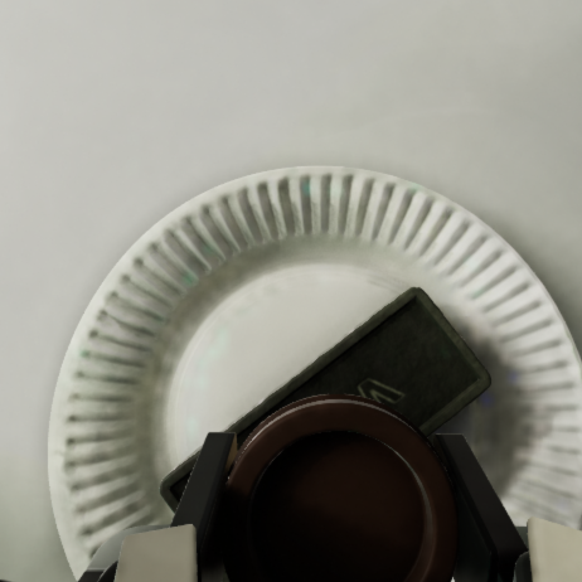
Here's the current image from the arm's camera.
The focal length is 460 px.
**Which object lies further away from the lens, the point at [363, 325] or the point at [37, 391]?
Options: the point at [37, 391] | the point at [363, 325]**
the point at [37, 391]

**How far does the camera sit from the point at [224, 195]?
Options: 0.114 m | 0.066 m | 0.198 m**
0.198 m

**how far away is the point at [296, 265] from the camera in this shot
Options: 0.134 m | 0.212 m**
0.212 m

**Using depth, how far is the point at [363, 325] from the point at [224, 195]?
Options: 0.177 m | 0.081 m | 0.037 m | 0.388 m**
0.081 m

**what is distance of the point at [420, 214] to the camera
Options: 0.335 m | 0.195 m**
0.195 m

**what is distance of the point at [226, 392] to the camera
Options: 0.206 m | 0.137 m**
0.206 m

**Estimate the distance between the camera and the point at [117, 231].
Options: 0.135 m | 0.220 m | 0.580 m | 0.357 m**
0.220 m

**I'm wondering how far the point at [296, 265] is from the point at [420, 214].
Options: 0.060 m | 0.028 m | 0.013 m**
0.060 m

